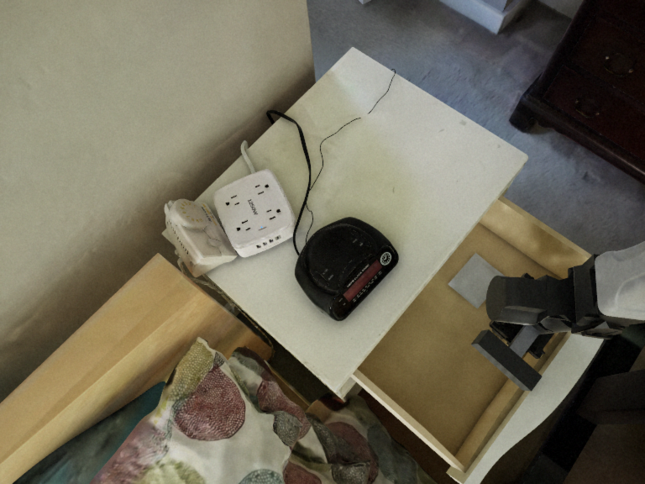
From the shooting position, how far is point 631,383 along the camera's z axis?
94.5 cm

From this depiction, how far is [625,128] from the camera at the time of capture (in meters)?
1.271

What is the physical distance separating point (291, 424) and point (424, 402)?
22.3 centimetres

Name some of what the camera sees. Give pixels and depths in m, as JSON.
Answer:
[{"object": "black alarm clock", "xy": [347, 252], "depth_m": 0.653}, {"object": "dark wooden furniture", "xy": [568, 86], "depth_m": 1.299}]

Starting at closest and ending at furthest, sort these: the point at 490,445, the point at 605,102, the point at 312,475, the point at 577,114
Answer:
the point at 490,445, the point at 312,475, the point at 605,102, the point at 577,114

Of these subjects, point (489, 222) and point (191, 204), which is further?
point (489, 222)

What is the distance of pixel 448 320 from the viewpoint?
2.758 feet

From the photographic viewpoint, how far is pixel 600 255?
50.5cm

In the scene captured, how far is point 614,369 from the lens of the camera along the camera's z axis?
1.134 m

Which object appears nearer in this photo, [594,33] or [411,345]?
[411,345]

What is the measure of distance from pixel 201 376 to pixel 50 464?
0.223 meters

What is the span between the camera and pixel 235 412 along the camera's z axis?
2.292 feet

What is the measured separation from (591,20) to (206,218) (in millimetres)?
1018

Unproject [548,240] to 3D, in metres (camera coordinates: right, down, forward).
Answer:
(0.368, -0.002, 0.782)

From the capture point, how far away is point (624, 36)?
1092mm

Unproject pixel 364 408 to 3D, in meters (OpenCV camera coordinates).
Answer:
(0.095, 0.372, 1.074)

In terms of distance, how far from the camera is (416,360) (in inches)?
32.34

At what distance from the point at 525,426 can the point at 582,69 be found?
3.239 ft
